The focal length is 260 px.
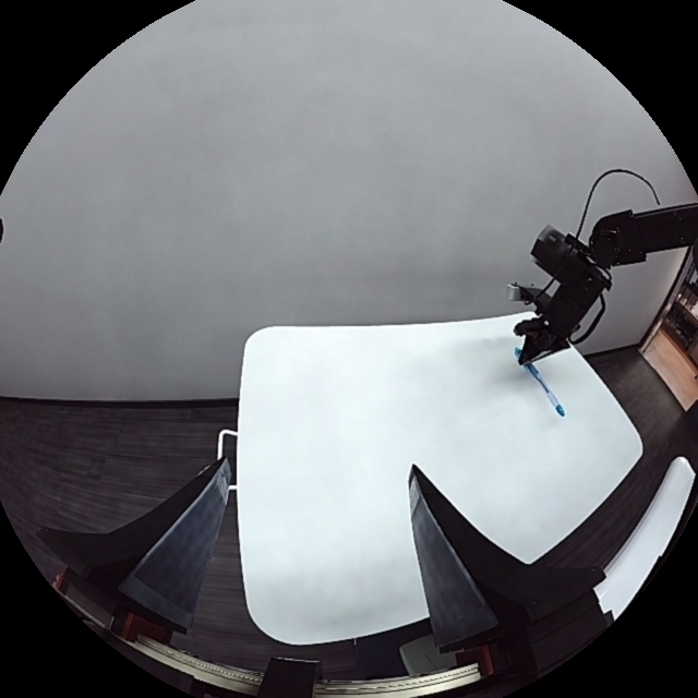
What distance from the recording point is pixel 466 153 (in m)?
0.540

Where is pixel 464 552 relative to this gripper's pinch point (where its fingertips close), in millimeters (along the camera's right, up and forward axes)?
(46, -6, -48)

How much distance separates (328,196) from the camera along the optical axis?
596 mm

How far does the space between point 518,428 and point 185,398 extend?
120.3 centimetres

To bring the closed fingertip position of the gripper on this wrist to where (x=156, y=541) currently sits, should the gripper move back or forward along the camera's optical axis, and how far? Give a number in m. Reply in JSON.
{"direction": "back", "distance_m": 0.055}

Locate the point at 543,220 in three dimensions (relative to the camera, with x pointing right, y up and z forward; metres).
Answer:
(0.721, 0.475, 0.703)

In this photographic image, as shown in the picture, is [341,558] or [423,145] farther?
[423,145]

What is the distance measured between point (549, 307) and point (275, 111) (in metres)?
0.683

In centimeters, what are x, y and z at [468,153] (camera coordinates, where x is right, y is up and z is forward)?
(33.6, 55.0, 54.0)

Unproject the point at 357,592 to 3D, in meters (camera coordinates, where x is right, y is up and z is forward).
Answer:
(0.008, -0.231, 0.173)

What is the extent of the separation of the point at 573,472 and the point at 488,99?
0.893 meters

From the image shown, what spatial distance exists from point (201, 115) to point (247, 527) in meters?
0.793

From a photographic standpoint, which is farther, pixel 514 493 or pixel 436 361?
pixel 436 361

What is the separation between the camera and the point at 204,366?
905mm

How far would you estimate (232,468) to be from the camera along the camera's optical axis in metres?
0.870

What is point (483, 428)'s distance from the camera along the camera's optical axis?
321 mm

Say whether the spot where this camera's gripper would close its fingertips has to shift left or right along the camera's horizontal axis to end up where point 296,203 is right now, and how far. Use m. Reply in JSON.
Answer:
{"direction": "left", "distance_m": 0.122}

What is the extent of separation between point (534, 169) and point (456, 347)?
28.92 inches

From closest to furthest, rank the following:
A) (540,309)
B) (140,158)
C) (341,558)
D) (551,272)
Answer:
(341,558)
(551,272)
(540,309)
(140,158)

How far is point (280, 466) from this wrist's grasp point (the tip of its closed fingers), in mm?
198

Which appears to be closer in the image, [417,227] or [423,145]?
[423,145]

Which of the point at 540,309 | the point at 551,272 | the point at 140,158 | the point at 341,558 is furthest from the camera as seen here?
the point at 140,158

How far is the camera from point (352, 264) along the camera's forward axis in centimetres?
74.4

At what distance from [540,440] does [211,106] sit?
0.934 m

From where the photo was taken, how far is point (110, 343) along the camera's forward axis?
72.8 cm

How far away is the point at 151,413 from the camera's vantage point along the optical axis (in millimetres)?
984

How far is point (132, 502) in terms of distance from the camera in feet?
2.179
